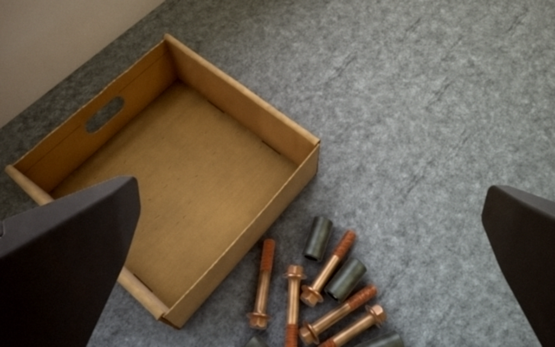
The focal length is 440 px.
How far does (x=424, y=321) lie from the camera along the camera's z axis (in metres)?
0.36

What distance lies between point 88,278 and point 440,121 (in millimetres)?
414

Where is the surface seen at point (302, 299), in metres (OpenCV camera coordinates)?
(0.021, 0.102, 0.359)

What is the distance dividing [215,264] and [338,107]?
0.703ft

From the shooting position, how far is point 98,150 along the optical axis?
16.80 inches

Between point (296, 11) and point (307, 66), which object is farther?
point (296, 11)

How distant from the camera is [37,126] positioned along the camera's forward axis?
0.44 meters

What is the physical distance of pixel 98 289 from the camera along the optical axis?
0.296ft

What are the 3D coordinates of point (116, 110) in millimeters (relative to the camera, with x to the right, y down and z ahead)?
(-164, -64, 449)

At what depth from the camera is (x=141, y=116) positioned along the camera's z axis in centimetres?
44.3

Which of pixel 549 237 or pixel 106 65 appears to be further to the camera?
pixel 106 65

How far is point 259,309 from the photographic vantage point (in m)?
0.35

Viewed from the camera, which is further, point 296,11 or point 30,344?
point 296,11

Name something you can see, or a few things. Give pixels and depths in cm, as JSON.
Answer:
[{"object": "brown box", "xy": [178, 142], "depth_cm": 43.0}, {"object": "copper bolt", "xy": [293, 292], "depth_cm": 35.9}, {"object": "dark grey sleeve", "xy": [349, 269], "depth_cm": 36.3}]

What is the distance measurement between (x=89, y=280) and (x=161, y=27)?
458 millimetres

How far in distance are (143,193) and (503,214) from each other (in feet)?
1.16

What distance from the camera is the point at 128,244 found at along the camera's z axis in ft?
0.34

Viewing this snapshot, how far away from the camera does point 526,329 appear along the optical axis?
0.36 m
